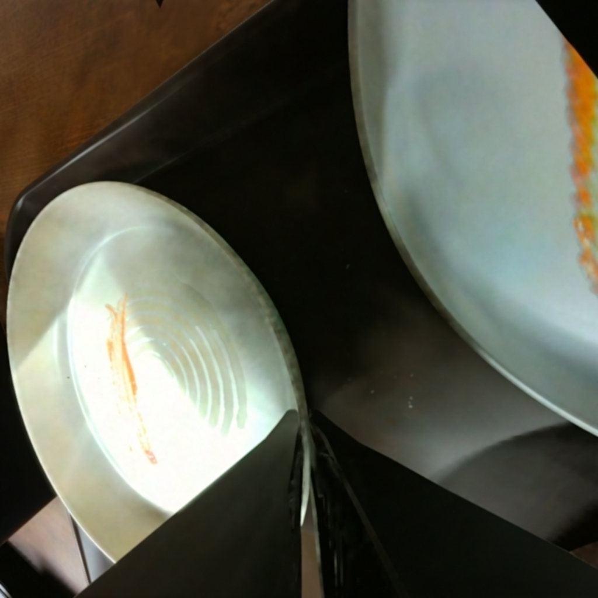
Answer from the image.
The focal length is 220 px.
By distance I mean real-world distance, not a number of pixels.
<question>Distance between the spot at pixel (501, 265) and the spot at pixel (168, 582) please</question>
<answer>84mm</answer>
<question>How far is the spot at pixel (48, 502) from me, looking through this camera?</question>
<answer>168mm</answer>
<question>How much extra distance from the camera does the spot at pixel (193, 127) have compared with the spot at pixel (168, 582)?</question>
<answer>68mm</answer>
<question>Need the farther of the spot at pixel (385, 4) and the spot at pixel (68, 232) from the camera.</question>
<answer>the spot at pixel (68, 232)</answer>
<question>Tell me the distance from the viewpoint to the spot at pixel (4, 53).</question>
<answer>139mm</answer>
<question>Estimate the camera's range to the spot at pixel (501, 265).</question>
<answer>58mm</answer>
